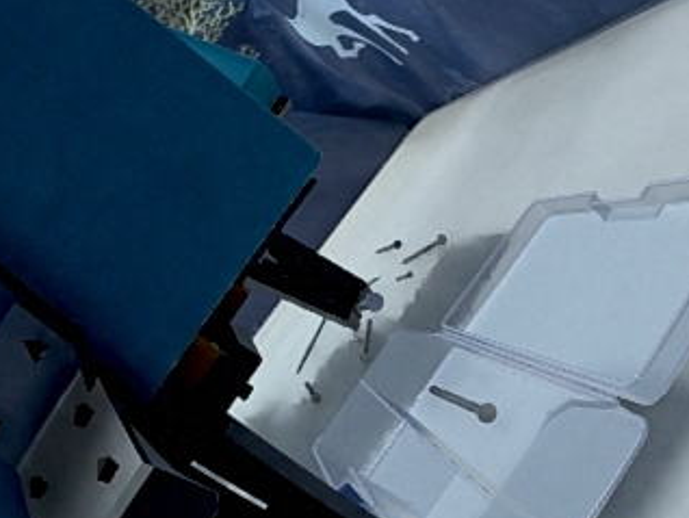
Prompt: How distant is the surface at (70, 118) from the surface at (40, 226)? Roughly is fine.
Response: 0.02 meters

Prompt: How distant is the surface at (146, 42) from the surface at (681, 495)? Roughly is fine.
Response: 0.14 meters

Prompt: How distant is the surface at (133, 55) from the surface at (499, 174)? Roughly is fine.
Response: 0.30 meters

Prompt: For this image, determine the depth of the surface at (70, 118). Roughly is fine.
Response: 0.11 meters

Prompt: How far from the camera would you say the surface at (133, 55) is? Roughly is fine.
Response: 0.11 meters

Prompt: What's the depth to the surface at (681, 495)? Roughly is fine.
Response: 0.12 meters

